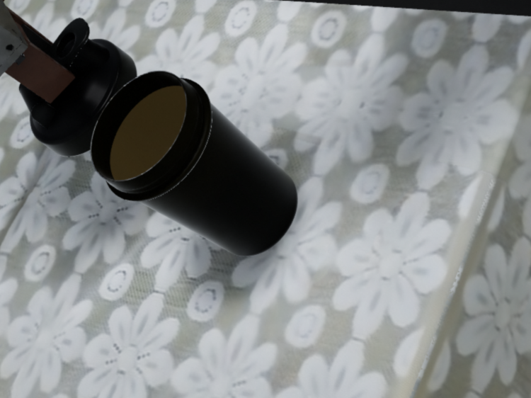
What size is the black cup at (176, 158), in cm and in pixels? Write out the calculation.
Actual span: about 14.9 cm
Opposite edges: (113, 95), (267, 250)
Span in the image = sqrt((267 - 113)^2 + (250 - 95)^2) = 218 px
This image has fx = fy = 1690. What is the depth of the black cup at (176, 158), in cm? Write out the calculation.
Distance from the camera = focal length * actual span / span in the image = 1690 * 14.9 / 218 = 115.5 cm
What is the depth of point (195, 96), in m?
1.076
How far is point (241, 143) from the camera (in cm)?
110.5
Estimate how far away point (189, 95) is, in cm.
107.1
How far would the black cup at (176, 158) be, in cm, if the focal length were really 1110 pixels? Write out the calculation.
Distance from the camera = focal length * actual span / span in the image = 1110 * 14.9 / 218 = 75.9 cm
